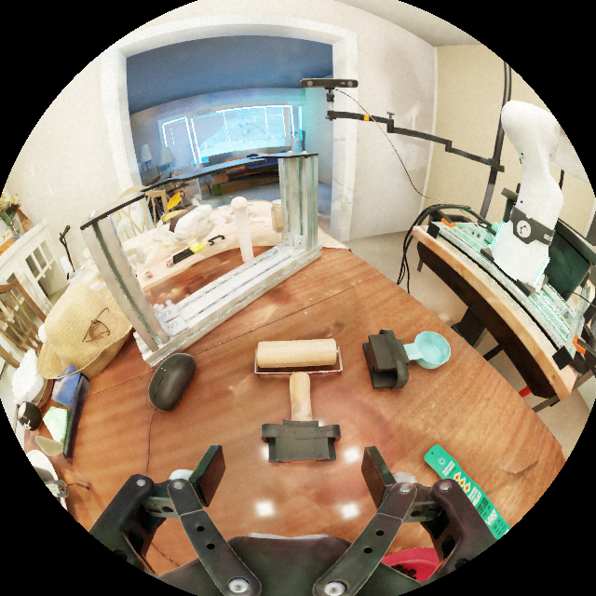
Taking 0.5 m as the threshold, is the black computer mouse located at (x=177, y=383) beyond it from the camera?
No
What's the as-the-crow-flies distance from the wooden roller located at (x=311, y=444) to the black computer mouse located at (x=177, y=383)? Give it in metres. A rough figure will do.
That's roughly 0.21 m.
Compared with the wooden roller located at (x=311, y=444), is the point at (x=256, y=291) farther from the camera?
Yes
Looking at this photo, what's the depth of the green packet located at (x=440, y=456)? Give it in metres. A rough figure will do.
Approximately 0.19 m.
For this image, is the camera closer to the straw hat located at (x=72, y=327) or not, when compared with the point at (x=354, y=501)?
No
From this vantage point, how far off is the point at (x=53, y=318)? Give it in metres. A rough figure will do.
Approximately 0.23 m.
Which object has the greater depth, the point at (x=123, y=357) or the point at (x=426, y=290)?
I'd go with the point at (x=426, y=290).
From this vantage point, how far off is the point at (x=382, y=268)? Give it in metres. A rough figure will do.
Maybe 1.86 m.
